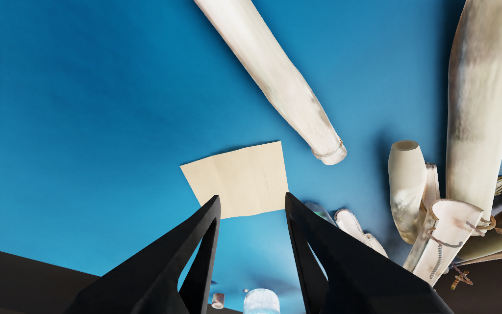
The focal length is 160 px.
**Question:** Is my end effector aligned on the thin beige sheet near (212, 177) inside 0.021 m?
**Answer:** nope

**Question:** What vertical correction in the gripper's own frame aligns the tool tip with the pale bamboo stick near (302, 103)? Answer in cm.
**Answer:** 6.4 up

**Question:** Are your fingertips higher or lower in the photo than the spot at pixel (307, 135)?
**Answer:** lower

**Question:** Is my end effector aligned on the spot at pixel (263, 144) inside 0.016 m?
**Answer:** nope

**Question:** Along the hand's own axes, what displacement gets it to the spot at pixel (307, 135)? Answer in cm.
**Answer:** 4.0 to the right, 4.1 up and 2.3 forward

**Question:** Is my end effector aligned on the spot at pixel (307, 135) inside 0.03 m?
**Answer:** nope

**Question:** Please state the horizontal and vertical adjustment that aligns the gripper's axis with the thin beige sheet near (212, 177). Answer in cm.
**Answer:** 4.0 to the left and 1.2 down

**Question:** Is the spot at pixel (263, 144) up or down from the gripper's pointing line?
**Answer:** up

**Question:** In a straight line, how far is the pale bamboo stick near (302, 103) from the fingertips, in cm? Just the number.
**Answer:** 7.4

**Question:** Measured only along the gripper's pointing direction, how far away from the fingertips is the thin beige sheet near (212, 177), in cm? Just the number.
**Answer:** 4.5

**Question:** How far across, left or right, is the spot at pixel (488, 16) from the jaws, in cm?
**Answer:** 12.4 to the right

